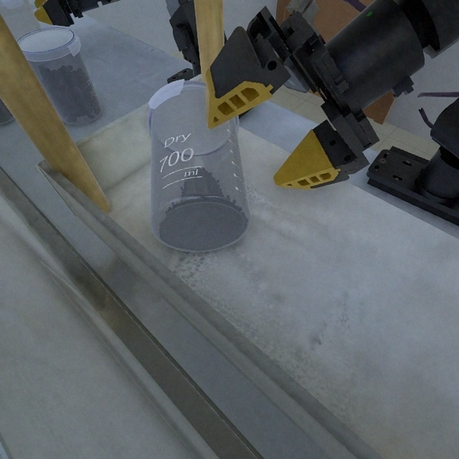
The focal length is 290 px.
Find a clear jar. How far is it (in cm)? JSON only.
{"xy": [199, 183], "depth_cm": 21.4}
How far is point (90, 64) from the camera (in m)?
0.733
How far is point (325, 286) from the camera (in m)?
0.254
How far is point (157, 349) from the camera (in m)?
0.314
